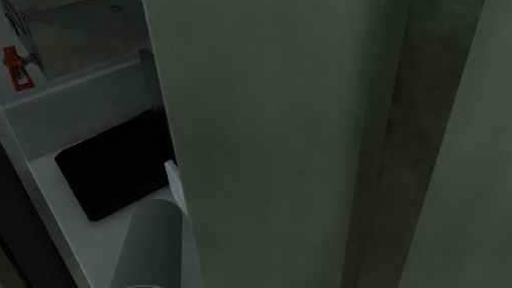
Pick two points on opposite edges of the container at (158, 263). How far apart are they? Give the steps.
Actual size ≈ 10.6 cm
Edge pixels: (117, 265), (180, 286)
Size in the image = sqrt((180 - 117)^2 + (286 - 265)^2) = 66 px
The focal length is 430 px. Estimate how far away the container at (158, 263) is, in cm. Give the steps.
Distance from the camera = focal length * actual size / size in the image = 430 * 10.6 / 66 = 69.1 cm
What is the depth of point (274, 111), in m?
0.113
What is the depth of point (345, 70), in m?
0.108
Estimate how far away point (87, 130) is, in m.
1.041
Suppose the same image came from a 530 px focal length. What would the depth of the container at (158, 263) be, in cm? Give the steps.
Distance from the camera = focal length * actual size / size in the image = 530 * 10.6 / 66 = 85.1 cm
